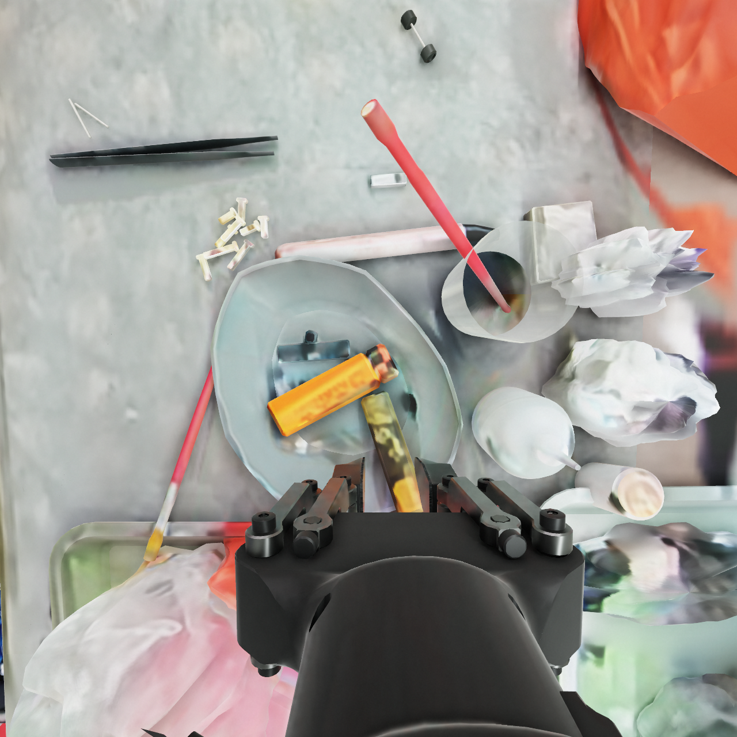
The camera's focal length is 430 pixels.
Prompt: what depth is the small cylindrical container at column 607, row 486 at
I need it in millimetres. Answer in a sentence.
Response: The estimated depth of the small cylindrical container at column 607, row 486 from the camera is 241mm.

Prompt: Are the camera and the clear cup at column 487, row 287 separated by more than 500mm?
Response: no

Prompt: Is the gap between the camera and the white crumpled bag at column 606, row 397 smaller than 500mm?
Response: yes

